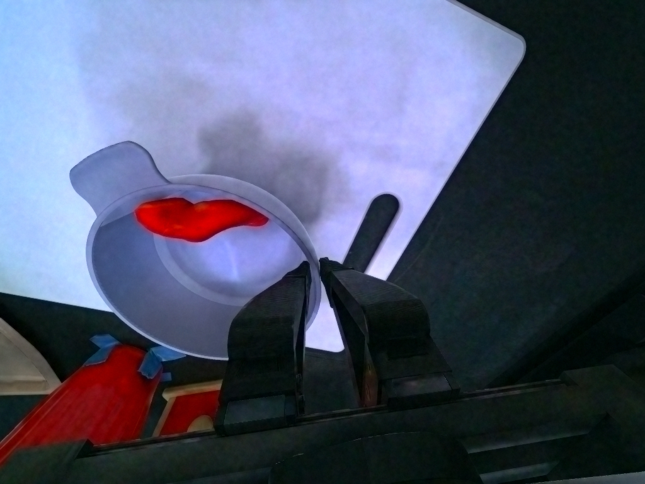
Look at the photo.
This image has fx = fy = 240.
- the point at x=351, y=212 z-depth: 17 centimetres
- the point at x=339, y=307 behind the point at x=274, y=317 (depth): 5 centimetres
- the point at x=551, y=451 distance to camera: 7 centimetres
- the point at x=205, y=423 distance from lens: 23 centimetres
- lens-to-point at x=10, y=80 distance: 13 centimetres
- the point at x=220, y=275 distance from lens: 19 centimetres
